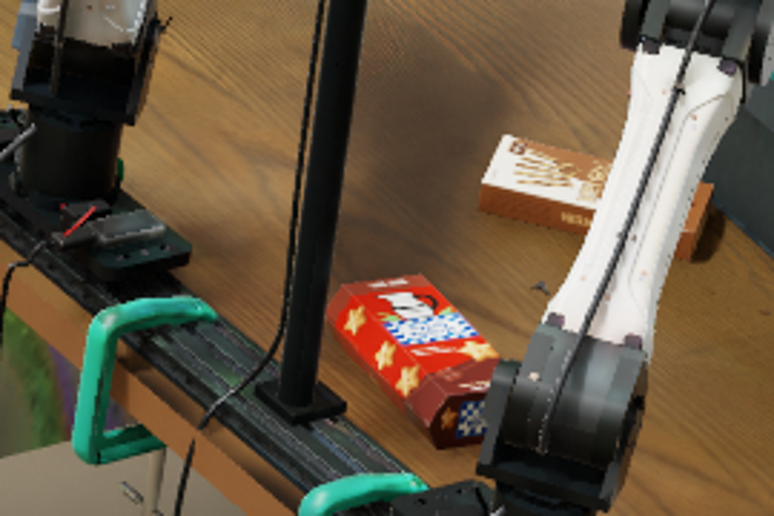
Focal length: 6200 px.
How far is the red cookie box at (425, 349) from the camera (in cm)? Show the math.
Actual span ~ 7.3 cm
Edges: (381, 392), (461, 317)
Span in the image = sqrt((461 - 381)**2 + (392 - 317)**2) = 110 px
Depth = focal length * actual span / span in the image = 6200 * 7.3 / 110 = 411.5 cm
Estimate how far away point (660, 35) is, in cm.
371.6
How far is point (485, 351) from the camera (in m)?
3.904
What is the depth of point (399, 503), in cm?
371.1
